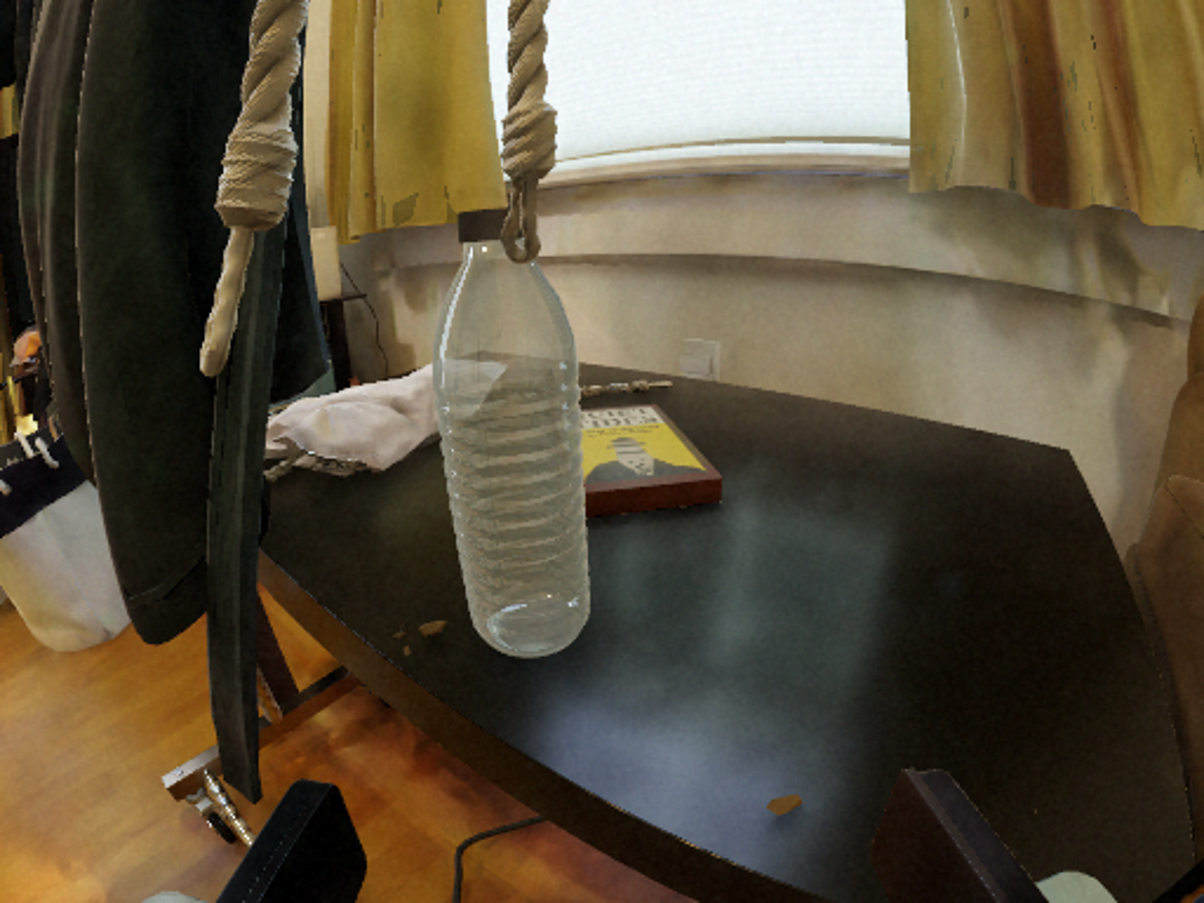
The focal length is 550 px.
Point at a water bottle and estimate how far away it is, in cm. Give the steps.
Position in the image: (518, 504)
Opposite edges: (442, 437), (580, 428)
Apparent span = √((580 − 442)² + (437 − 428)²) = 138 px
Physical span ≈ 5.5 cm
Distance = focal length × physical span / apparent span = 550 × 5.5 / 138 = 21.9 cm
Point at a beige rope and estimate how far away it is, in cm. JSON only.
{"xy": [259, 203], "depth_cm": 8.4}
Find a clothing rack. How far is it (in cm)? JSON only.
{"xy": [191, 784], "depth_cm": 45.1}
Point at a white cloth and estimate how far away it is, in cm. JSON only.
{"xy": [349, 436], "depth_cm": 43.4}
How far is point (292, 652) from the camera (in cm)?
83.6
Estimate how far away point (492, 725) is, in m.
0.212
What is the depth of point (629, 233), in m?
1.076
